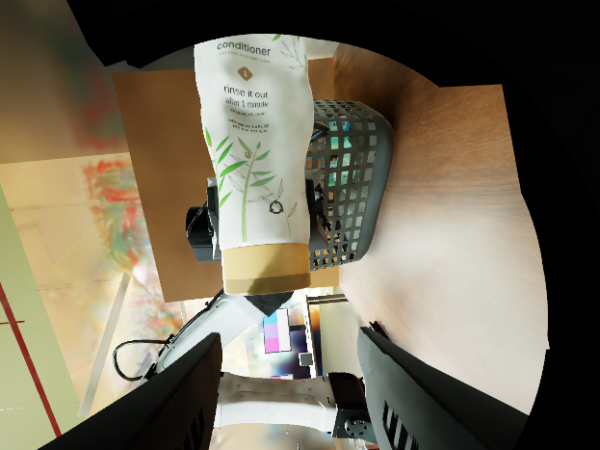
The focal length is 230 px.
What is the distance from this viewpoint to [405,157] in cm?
42.2

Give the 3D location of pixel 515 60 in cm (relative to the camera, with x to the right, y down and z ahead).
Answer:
(1.0, -0.8, 1.3)

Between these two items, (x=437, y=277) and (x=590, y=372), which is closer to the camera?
(x=590, y=372)

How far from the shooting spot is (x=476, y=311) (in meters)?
0.295

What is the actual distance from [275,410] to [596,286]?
1.440ft

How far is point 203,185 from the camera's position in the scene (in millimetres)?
805

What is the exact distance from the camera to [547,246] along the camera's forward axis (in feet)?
0.043

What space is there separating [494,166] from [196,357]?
320mm

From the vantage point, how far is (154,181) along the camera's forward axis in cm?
77.0

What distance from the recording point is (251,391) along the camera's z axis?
0.343 m

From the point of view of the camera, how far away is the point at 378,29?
0.56 inches

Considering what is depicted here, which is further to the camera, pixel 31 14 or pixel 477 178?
pixel 31 14

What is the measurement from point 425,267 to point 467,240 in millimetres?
98

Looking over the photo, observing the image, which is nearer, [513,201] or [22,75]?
[513,201]

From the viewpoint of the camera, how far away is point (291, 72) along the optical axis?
146 mm

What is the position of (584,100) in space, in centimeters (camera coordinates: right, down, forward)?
(1.4, -0.6, 1.3)

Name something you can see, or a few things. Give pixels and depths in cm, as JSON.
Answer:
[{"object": "white squeeze tube", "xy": [240, 68], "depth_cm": 13.1}, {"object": "grey plastic basket", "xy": [354, 209], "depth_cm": 49.1}]

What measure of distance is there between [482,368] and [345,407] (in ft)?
0.632
